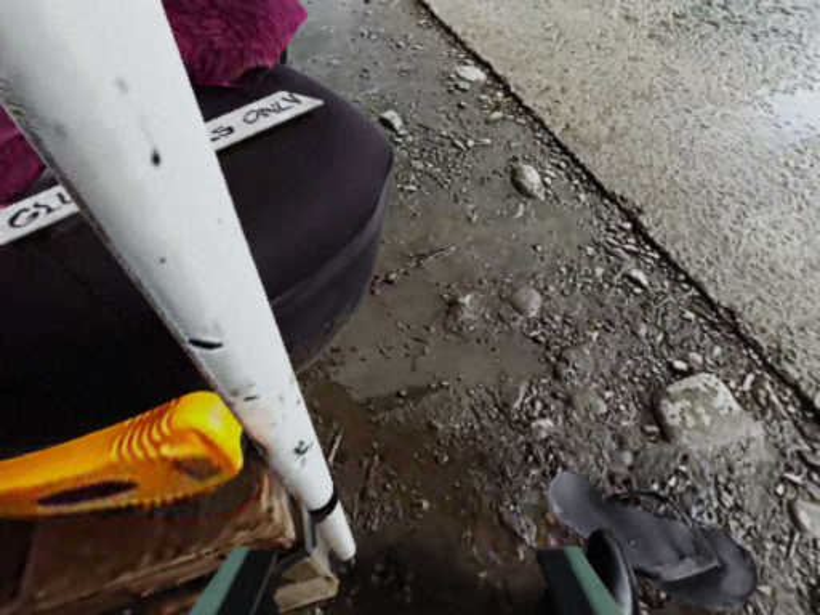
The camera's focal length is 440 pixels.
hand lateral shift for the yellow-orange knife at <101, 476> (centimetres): left: 10.5
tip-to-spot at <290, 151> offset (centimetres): left: 4.3 / up: 12.9 / forward: 4.6
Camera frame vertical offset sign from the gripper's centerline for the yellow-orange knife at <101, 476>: up
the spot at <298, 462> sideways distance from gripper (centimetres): left: 4.5
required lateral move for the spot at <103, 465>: left
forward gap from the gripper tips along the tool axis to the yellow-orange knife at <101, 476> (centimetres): 1.6
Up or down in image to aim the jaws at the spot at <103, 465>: up
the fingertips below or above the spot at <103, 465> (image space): below
